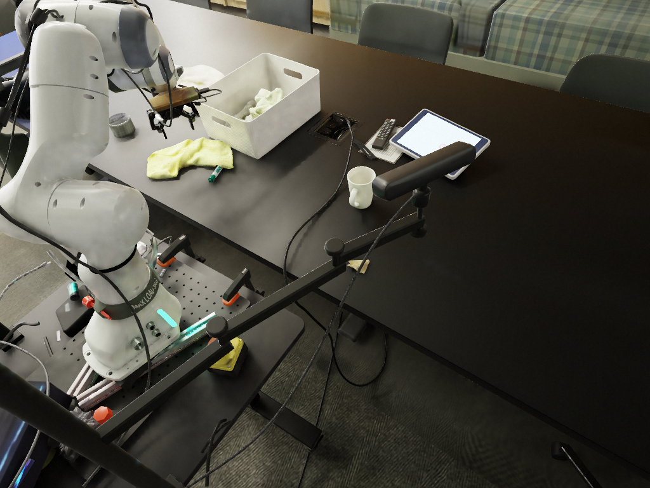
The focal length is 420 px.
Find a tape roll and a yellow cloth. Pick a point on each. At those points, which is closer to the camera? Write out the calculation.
Tape roll: pixel (120, 122), depth ≈ 167.5 cm
Yellow cloth: pixel (173, 161), depth ≈ 145.9 cm
Depths: 145.9 < 167.5
Closer: yellow cloth
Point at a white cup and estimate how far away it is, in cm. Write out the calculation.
Pixel: (362, 182)
Edge pixels: (361, 166), (361, 209)
Apparent span = 209 - 166 = 43 px
Actual span ≈ 12.6 cm
Distance from the camera = focal length · actual span / apparent span = 420 · 12.6 / 43 = 123.1 cm
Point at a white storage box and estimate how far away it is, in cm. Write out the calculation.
Pixel: (263, 74)
Edge pixels: (213, 138), (306, 66)
Apparent span = √((306 - 213)² + (138 - 66)²) = 118 px
Actual span ≈ 43.3 cm
Distance from the camera = focal length · actual span / apparent span = 420 · 43.3 / 118 = 154.1 cm
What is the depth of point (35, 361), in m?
0.982
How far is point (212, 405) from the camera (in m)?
0.885
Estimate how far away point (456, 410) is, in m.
1.587
